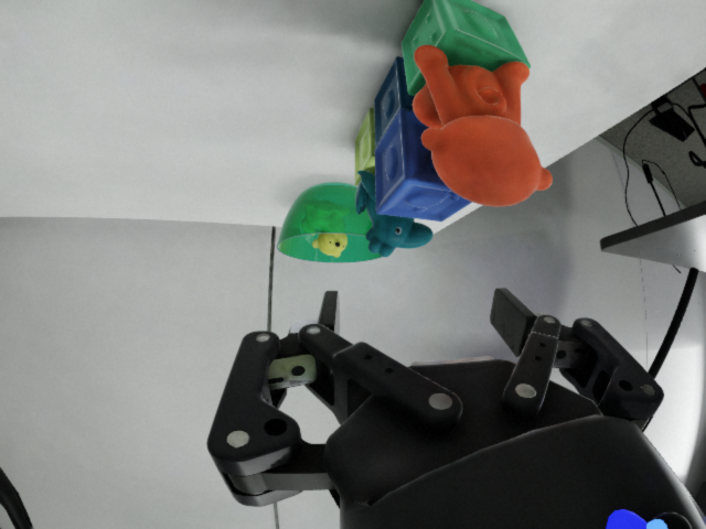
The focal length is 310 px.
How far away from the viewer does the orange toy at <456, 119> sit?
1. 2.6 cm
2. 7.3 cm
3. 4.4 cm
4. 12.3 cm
4. 12.3 cm
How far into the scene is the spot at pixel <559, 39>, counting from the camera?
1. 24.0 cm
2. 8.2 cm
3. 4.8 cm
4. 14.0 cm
4. 14.0 cm
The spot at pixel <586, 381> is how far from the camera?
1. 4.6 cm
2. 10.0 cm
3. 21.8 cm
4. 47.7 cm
2. 10.0 cm
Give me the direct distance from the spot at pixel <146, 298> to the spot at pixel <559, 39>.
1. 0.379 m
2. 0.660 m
2. 0.660 m
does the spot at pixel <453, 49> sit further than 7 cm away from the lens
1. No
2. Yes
2. Yes
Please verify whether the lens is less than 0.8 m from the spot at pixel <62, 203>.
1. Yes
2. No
1. Yes
